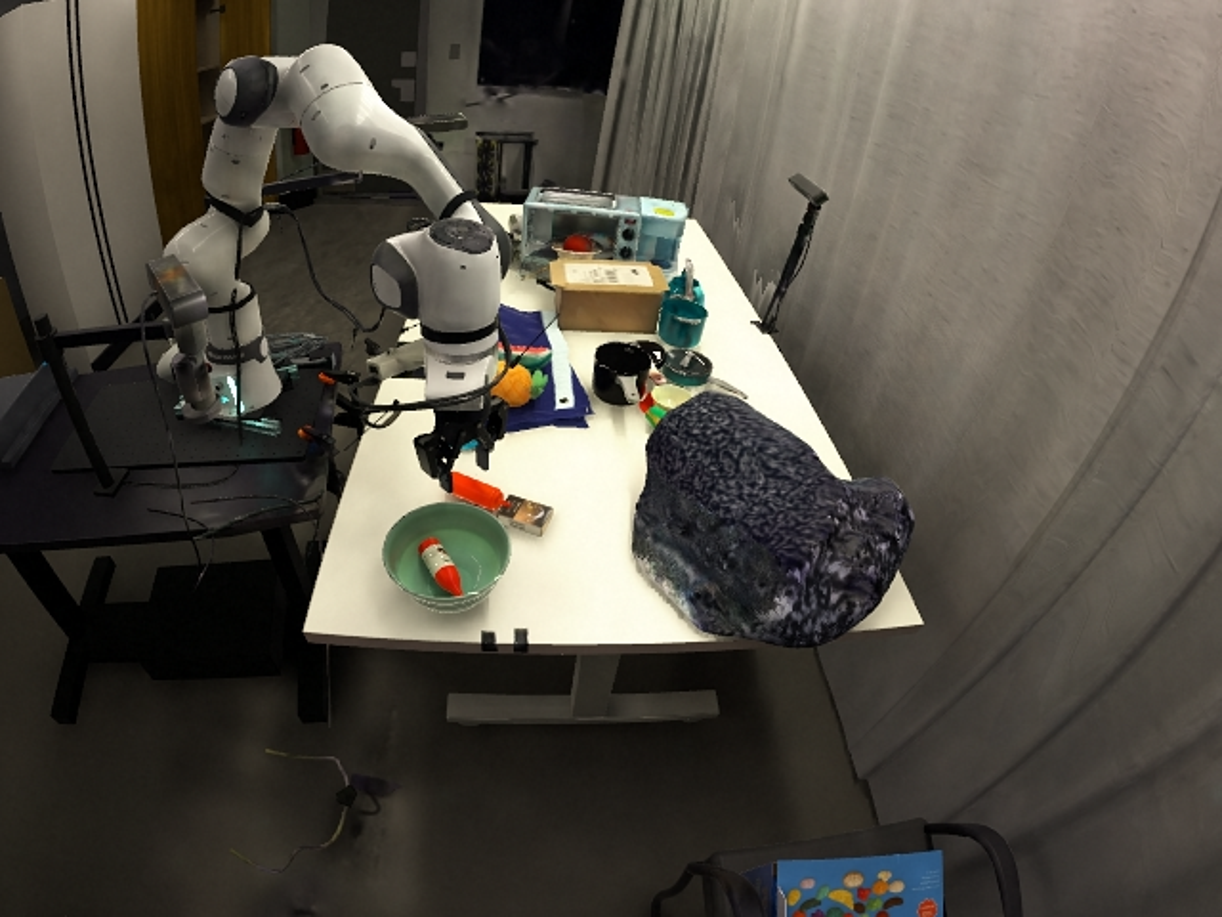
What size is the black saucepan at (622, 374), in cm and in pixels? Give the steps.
Physical span ≈ 10.5 cm
Endpoints: (593, 368), (647, 379)
Span in pixels = √((647 − 593)² + (379 − 368)²) = 55 px
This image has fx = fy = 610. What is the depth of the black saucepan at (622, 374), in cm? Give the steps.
Depth = focal length × physical span / span in pixels = 610 × 10.5 / 55 = 116.5 cm
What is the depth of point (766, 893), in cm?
67.3
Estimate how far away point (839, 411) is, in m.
1.610
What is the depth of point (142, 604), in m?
1.414
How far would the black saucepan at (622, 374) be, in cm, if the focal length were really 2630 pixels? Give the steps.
Depth = focal length × physical span / span in pixels = 2630 × 10.5 / 55 = 502.1 cm
